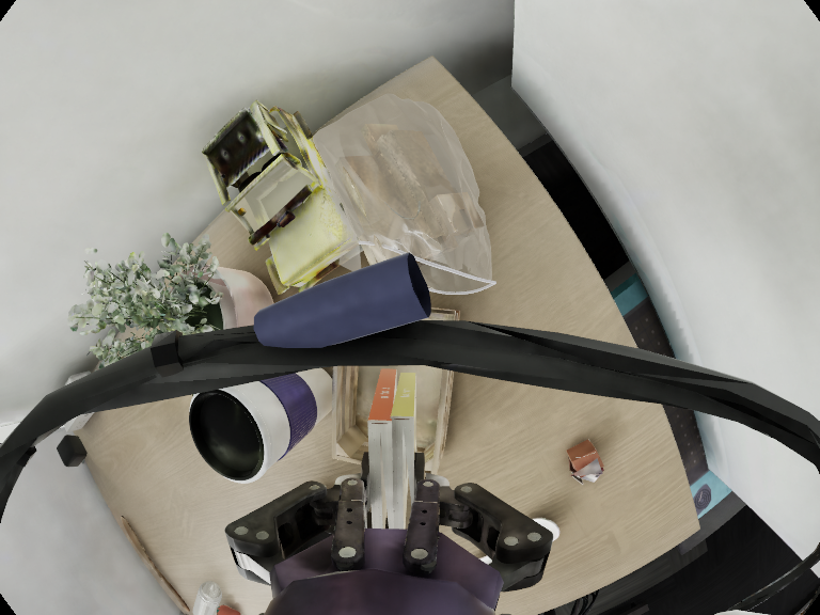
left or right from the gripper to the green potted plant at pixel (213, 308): left
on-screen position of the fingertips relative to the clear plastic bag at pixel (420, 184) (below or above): below
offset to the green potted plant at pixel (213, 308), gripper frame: 19.7 cm left, 9.5 cm up, 12.3 cm forward
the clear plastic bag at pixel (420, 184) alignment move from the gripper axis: 1.8 cm right, 19.8 cm up
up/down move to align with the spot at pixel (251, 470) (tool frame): 3.5 cm down
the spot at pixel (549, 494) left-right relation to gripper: right
